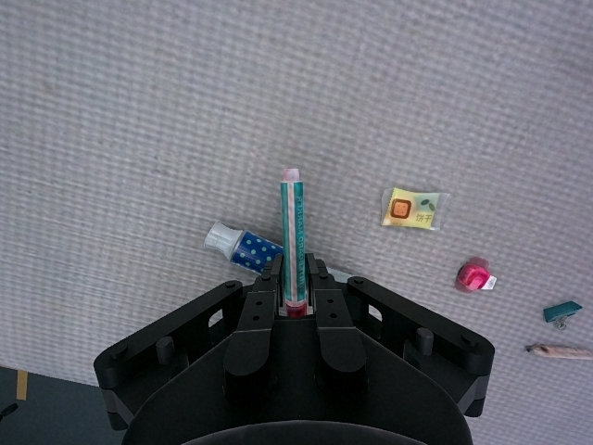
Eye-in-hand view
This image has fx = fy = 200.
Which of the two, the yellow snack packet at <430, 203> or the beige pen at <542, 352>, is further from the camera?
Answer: It would be the beige pen.
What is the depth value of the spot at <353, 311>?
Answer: About 10.5 cm.
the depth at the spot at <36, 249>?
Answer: It's about 23.6 cm away.
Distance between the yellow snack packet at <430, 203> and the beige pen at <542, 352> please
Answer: Somewhere around 25.4 cm.
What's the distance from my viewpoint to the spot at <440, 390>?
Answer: Somewhere near 5.3 cm.
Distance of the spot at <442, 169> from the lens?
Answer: Somewhere near 21.9 cm.
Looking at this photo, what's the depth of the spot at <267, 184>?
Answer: 22.1 cm.
